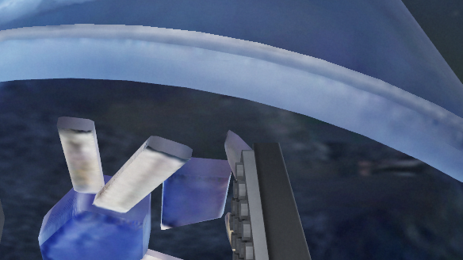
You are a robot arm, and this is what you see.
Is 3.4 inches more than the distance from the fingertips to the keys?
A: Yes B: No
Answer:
A
